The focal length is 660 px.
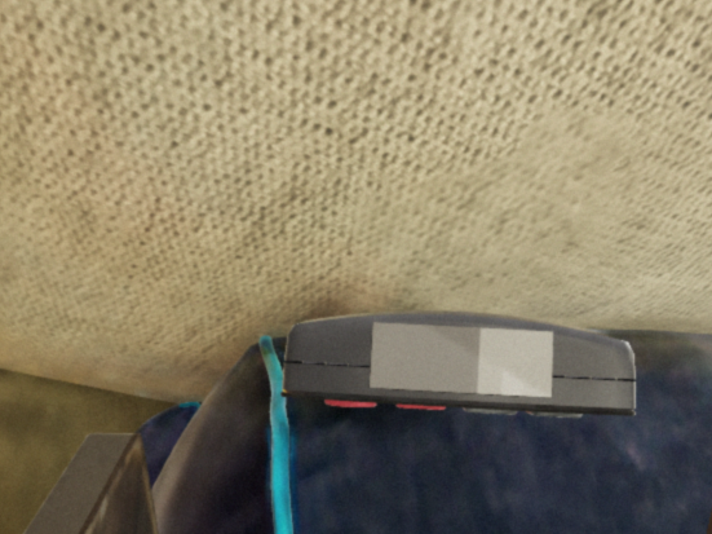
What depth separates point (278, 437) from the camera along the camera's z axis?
0.177 m

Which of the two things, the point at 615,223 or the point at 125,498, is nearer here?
the point at 125,498

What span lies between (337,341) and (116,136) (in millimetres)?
95

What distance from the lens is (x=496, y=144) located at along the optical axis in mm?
153

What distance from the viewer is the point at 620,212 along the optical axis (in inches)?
6.84

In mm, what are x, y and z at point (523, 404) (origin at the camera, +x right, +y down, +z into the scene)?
(22, 18, 86)

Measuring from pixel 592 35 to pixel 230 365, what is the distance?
0.607 ft

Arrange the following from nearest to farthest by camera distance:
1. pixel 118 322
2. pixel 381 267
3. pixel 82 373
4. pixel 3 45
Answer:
pixel 3 45 < pixel 381 267 < pixel 118 322 < pixel 82 373

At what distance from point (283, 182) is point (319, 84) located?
0.033 metres

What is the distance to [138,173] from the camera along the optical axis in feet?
0.547

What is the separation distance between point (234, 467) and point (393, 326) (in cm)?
11.2

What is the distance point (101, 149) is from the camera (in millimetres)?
162

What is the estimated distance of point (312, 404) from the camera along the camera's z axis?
191 mm

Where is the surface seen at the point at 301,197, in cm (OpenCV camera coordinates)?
(-1.4, -1.8, 17.1)

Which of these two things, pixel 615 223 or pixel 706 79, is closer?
pixel 706 79

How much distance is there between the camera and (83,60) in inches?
5.55

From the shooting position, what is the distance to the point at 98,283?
0.216m
